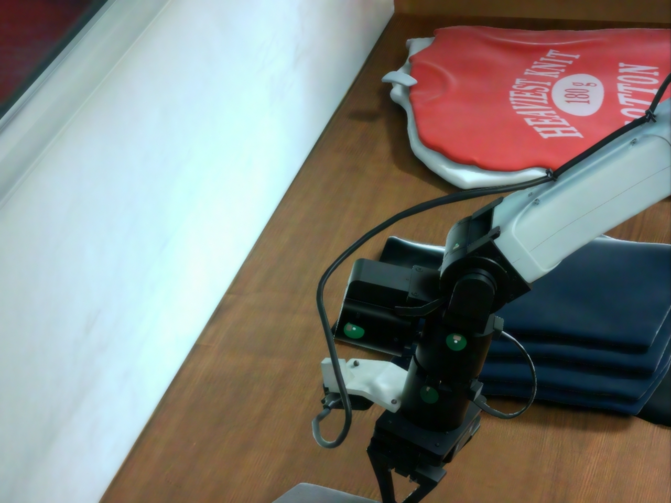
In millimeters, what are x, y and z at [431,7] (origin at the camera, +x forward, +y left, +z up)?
(2754, -132, 336)

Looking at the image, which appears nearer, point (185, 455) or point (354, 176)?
point (185, 455)

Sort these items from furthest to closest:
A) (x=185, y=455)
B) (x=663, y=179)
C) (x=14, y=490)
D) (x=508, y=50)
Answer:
(x=508, y=50)
(x=185, y=455)
(x=14, y=490)
(x=663, y=179)

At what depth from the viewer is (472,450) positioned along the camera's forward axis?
1870 millimetres

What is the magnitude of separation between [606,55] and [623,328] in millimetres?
682

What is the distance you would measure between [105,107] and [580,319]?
1.673ft

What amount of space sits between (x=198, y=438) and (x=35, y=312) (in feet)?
1.00

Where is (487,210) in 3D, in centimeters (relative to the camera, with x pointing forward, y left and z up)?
(162.8, -12.4, 3.3)

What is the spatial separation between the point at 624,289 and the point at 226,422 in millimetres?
415

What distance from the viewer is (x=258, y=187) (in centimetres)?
223.5

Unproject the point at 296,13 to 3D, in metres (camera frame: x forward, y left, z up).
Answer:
(2.323, 0.045, 0.276)

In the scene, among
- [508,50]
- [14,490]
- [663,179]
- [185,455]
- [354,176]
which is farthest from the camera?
[508,50]

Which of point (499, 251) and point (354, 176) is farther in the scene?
point (354, 176)

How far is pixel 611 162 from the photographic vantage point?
5.072ft

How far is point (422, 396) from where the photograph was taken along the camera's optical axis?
1677mm

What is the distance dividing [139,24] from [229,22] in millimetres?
234

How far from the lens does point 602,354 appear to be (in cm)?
191.0

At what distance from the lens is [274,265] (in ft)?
7.19

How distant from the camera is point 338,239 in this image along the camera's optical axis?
223.1cm

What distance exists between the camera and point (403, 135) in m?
2.44

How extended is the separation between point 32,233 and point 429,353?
34.2cm

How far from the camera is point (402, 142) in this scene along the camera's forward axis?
7.966 ft
